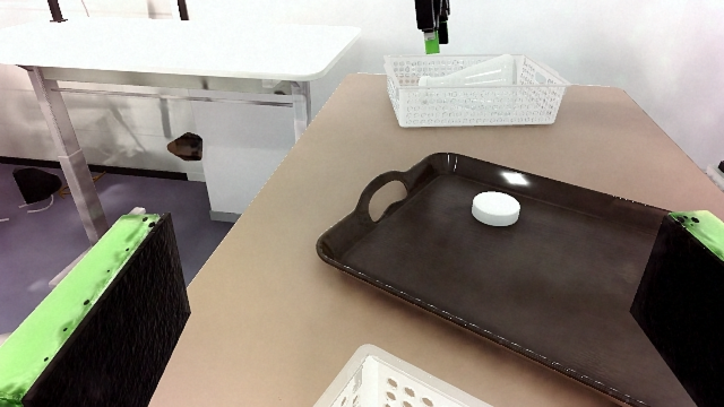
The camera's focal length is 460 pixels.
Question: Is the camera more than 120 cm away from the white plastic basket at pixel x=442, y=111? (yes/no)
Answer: No.

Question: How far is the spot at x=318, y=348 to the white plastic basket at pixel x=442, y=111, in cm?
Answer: 50.7

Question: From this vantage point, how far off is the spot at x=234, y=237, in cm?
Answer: 51.1

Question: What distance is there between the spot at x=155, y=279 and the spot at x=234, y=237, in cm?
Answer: 45.1

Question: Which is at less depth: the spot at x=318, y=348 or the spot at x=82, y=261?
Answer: spot at x=82, y=261

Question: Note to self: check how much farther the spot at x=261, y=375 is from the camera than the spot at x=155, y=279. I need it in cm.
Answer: 28.2

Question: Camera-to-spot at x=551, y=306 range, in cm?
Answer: 41.1

